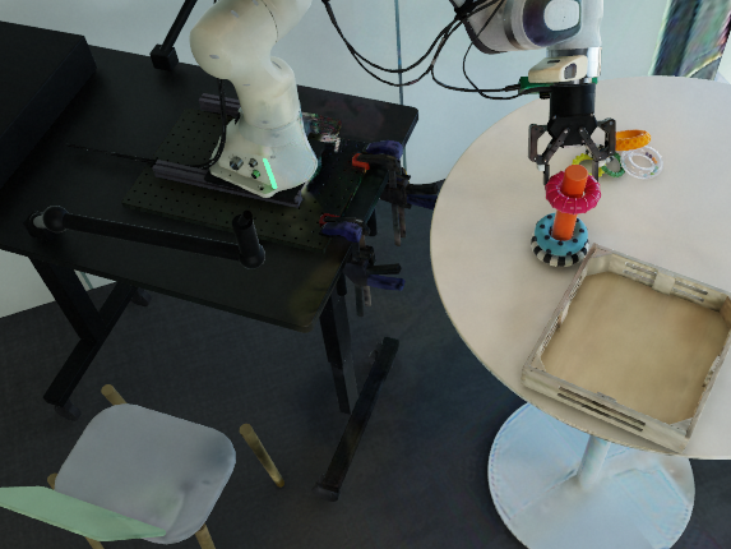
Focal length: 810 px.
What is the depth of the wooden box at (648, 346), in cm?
130.6
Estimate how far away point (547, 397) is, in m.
1.371
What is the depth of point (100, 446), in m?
2.099
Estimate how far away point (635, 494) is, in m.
2.375
